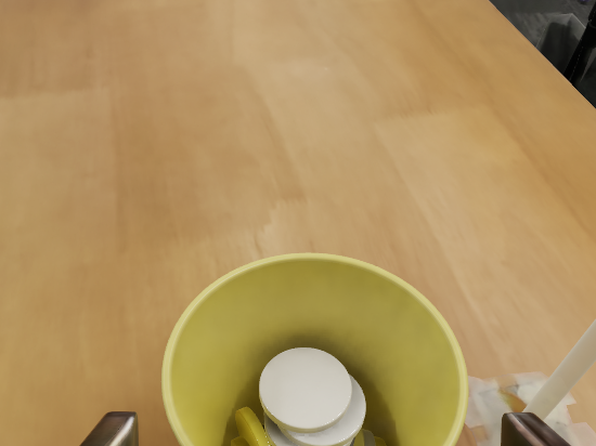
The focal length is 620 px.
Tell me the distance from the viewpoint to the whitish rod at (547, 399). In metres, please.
0.216m
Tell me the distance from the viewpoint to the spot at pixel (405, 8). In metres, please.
0.492m
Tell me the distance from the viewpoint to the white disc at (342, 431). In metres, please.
0.182m
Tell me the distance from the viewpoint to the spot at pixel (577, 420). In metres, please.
0.240m
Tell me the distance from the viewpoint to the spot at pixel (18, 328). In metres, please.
0.262m
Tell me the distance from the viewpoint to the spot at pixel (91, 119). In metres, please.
0.374m
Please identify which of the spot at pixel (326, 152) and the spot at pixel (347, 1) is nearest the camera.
the spot at pixel (326, 152)
